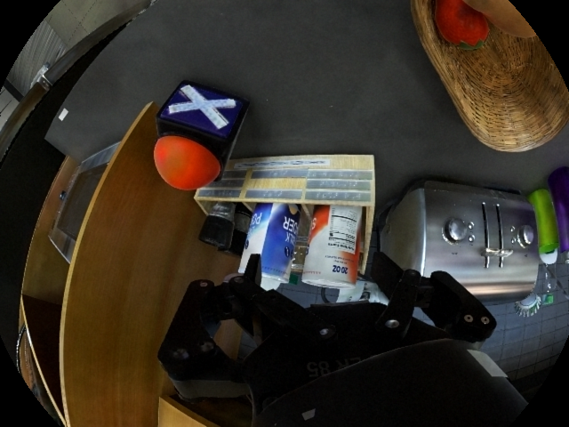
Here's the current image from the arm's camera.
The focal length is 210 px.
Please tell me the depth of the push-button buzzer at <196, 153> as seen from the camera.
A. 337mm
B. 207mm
B
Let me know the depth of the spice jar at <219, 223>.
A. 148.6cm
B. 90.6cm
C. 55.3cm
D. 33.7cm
D
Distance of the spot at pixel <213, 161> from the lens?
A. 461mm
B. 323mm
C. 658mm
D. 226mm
D
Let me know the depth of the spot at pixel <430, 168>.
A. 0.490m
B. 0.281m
B
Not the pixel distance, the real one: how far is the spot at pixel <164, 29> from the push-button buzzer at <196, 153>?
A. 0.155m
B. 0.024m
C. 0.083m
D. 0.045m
A
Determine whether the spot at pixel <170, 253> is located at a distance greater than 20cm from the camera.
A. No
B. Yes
B
